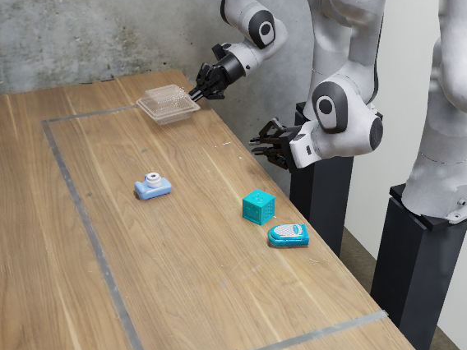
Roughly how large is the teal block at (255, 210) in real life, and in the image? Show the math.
Physical size ≈ 7.4 cm
Edge pixels: (251, 221), (264, 192)
Size in pixels = √((264 − 251)² + (221 − 192)²) = 32 px
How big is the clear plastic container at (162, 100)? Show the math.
Physical size ≈ 12.3 cm
Edge pixels: (152, 88), (182, 119)
Size in pixels = √((182 − 152)² + (119 − 88)²) = 43 px
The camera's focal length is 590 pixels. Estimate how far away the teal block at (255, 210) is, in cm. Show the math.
Depth = focal length × physical size / size in pixels = 590 × 7.4 / 32 = 136.4 cm
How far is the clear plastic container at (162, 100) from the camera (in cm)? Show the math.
Depth = focal length × physical size / size in pixels = 590 × 12.3 / 43 = 168.8 cm
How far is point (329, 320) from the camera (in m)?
1.126
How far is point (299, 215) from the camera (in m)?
1.383
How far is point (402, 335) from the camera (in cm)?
110.1
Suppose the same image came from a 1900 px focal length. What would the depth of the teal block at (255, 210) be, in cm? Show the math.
Depth = focal length × physical size / size in pixels = 1900 × 7.4 / 32 = 439.4 cm
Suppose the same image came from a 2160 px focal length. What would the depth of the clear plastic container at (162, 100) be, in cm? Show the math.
Depth = focal length × physical size / size in pixels = 2160 × 12.3 / 43 = 617.9 cm
